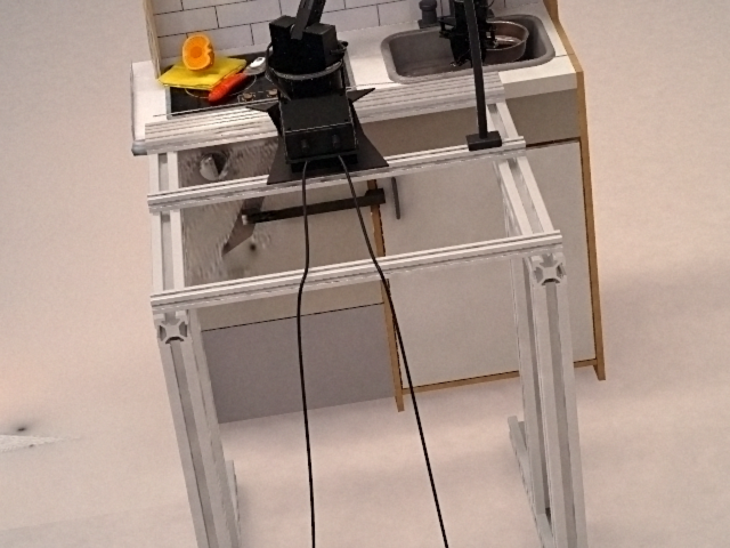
I'm wondering whether the orange halved toy at 199,45 is less wide than 0.06 meters. Yes or no?
=> yes
